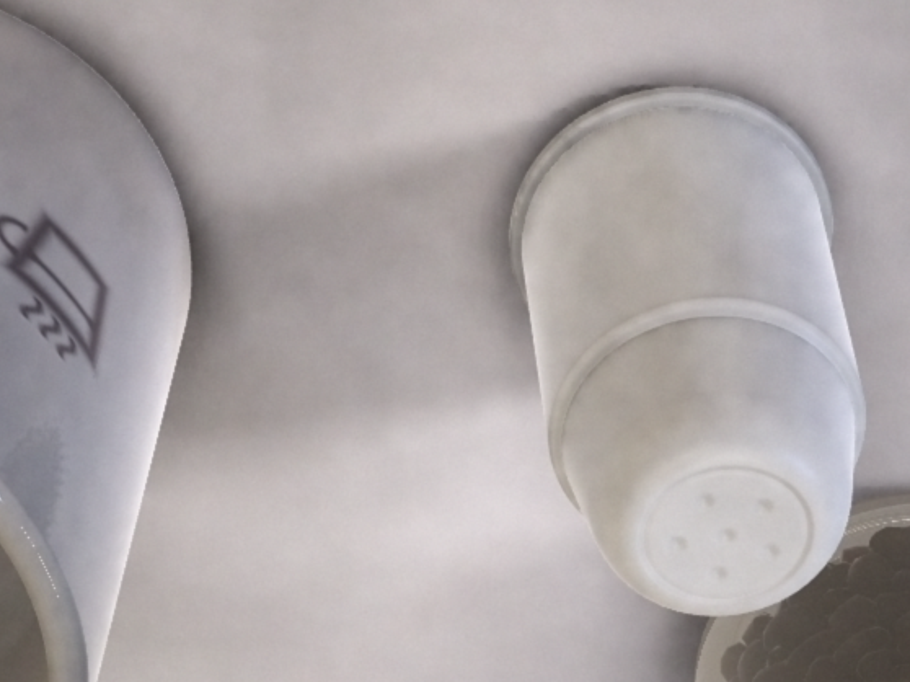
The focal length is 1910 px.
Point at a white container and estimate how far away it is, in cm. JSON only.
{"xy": [675, 225], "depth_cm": 23.4}
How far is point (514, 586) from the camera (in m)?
0.309
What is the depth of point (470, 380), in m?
0.288
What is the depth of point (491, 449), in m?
0.295
